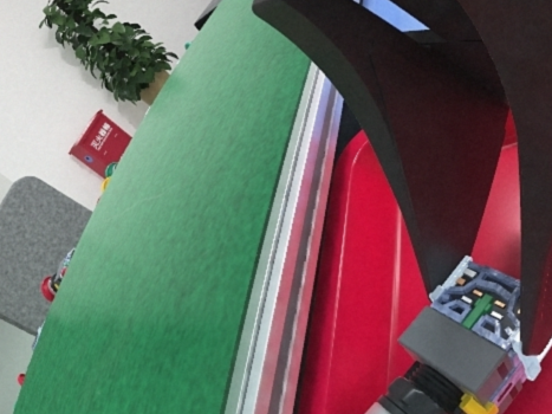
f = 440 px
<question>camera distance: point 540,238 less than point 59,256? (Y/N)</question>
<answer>Y</answer>
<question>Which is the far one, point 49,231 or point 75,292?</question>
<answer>point 49,231</answer>
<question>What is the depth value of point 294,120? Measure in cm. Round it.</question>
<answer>23</answer>
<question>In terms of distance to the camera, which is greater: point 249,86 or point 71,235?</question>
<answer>point 71,235</answer>
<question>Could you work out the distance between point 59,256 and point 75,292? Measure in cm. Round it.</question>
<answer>85</answer>
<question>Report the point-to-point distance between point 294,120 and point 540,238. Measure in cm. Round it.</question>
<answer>16</answer>
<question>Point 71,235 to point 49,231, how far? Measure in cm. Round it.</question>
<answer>6</answer>
